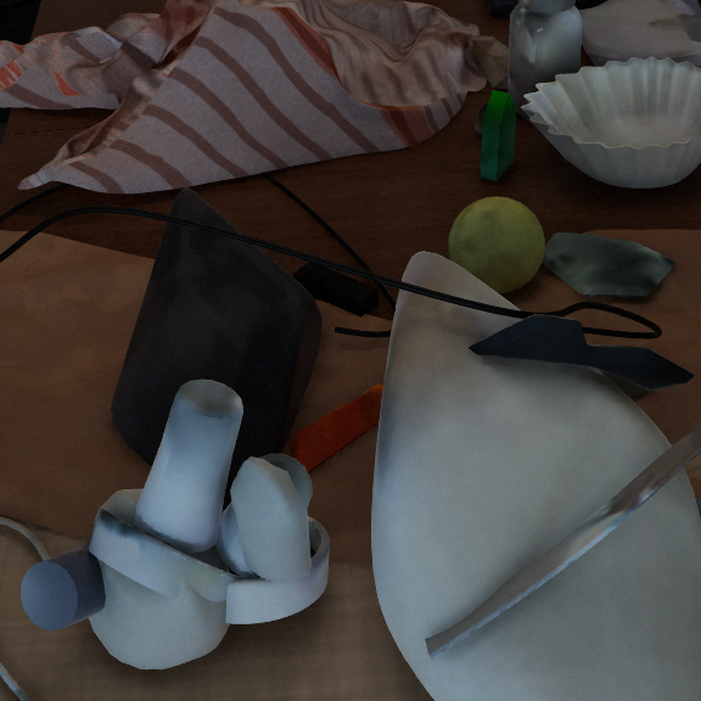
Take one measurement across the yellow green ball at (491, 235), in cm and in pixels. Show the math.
Physical size ≈ 6.3 cm
Edges: (460, 213), (538, 268)
Size in pixels = √((538 − 460)² + (268 − 213)²) = 95 px
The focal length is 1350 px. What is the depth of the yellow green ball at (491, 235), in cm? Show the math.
Distance from the camera = focal length × physical size ÷ size in pixels = 1350 × 6.3 ÷ 95 = 89.5 cm
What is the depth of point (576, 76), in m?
1.04
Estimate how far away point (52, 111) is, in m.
1.15
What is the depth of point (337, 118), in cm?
105.8
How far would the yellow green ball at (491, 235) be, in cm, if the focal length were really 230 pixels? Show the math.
Distance from the camera = focal length × physical size ÷ size in pixels = 230 × 6.3 ÷ 95 = 15.3 cm
